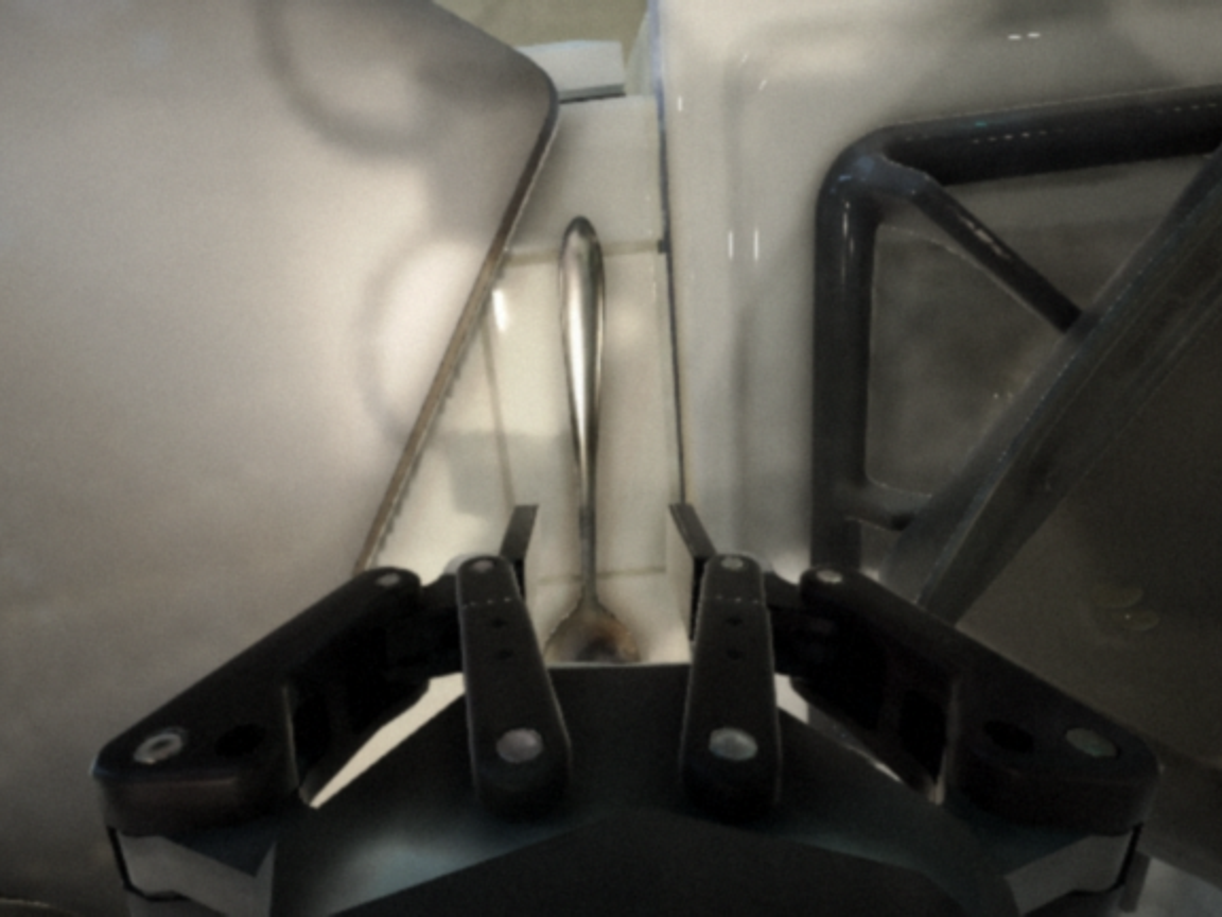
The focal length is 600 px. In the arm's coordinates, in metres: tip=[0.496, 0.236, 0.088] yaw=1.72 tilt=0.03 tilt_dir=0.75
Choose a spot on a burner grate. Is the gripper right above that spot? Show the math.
Burner grate: pixel (1119, 130)
Spot straight below the gripper: (597, 488)
Gap right in the image ~ 0.151 m
Gap up in the image ~ 0.110 m
Image right, in the arm's axes = (cos(yaw), sin(yaw)) = (cos(1.72), sin(1.72)) = (-0.149, 0.989)
Image up, in the arm's axes = (-sin(yaw), cos(yaw)) = (-0.989, -0.149)
Move = gap right * image right + gap up * image up = 0.151 * (-0.149, 0.989) + 0.110 * (-0.989, -0.149) = (-0.131, 0.133) m
Target = tip + move = (0.496, 0.236) + (-0.131, 0.133) = (0.365, 0.369) m
Distance to move = sqrt((-0.131)**2 + 0.133**2) = 0.187 m
Lined up (within 0.02 m)? 0.187 >= 0.02, so no
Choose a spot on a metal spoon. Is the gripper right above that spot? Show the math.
Metal spoon: pixel (601, 642)
Spot straight below the gripper: (597, 488)
Gap right in the image ~ 0.002 m
Gap up in the image ~ -0.061 m
Image right, in the arm's axes = (cos(yaw), sin(yaw)) = (cos(1.72), sin(1.72)) = (-0.149, 0.989)
Image up, in the arm's axes = (-sin(yaw), cos(yaw)) = (-0.989, -0.149)
Move = gap right * image right + gap up * image up = 0.002 * (-0.149, 0.989) + (-0.061) * (-0.989, -0.149) = (0.060, 0.011) m
Target = tip + move = (0.496, 0.236) + (0.060, 0.011) = (0.556, 0.247) m
Distance to move = sqrt(0.060**2 + 0.011**2) = 0.061 m
Lined up (within 0.02 m)? 0.061 >= 0.02, so no
